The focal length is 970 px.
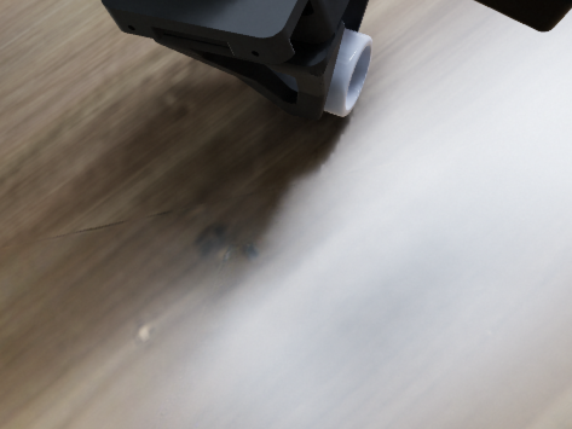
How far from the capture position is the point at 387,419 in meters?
0.348

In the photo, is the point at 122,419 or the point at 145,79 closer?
the point at 122,419

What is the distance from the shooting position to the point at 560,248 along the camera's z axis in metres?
0.370

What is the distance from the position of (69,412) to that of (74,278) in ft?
0.171

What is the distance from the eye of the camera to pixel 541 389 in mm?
349

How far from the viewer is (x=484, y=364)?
1.161ft

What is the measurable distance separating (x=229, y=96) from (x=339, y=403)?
5.38 inches

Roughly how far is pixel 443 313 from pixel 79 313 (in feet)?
0.453

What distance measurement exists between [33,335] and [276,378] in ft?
0.309

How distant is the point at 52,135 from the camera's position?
0.401 m

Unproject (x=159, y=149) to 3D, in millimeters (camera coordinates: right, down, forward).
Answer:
(-52, -27, 396)

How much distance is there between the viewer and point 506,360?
1.162 ft

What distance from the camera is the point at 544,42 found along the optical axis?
1.336 feet

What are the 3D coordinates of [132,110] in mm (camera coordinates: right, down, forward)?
(-64, -44, 404)

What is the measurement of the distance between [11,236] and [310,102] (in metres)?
0.131

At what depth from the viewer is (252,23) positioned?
0.921ft

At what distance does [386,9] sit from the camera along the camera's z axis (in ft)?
1.371

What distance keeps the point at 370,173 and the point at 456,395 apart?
94 mm

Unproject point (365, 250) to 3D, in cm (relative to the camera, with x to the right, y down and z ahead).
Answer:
(3.1, 1.4, 37.4)
